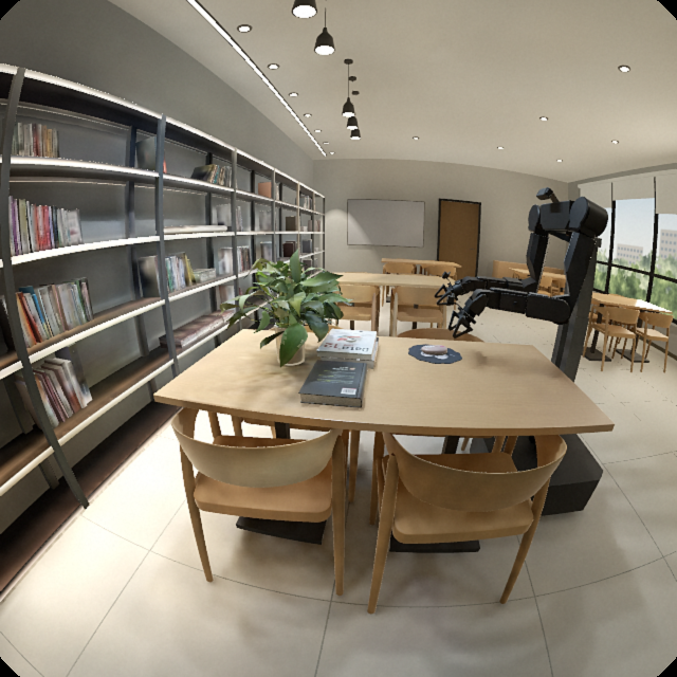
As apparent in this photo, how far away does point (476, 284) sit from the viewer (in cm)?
139.2

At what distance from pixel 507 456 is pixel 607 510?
0.91 meters

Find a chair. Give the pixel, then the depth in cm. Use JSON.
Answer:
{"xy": [226, 470], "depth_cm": 72.3}

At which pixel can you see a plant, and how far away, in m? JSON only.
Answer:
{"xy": [295, 291], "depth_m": 1.025}

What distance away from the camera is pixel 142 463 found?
1.54 meters

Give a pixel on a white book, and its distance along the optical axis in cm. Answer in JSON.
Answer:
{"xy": [350, 345], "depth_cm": 116.2}

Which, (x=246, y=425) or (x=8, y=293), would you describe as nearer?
(x=8, y=293)

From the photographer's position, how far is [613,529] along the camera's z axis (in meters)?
0.97

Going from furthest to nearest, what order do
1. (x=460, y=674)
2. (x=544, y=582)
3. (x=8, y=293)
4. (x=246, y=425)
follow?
(x=246, y=425) > (x=544, y=582) > (x=8, y=293) > (x=460, y=674)

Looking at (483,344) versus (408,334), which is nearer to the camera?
(483,344)

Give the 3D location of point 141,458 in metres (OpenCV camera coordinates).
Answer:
(-1.191, 0.725, 1.587)

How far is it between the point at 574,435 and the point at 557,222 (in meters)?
1.16

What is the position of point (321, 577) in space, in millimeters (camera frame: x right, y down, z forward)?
(-68, 928, 1006)

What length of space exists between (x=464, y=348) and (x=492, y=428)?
60.5 centimetres

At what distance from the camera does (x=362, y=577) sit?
1.01 metres

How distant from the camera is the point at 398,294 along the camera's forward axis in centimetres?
300.8

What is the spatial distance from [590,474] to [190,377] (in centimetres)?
177.1

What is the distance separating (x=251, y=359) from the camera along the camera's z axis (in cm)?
116.9

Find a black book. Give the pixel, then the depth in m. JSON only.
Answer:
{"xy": [330, 381], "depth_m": 0.933}

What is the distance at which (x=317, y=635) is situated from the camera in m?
0.76

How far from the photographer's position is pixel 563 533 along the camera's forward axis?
105.0 centimetres
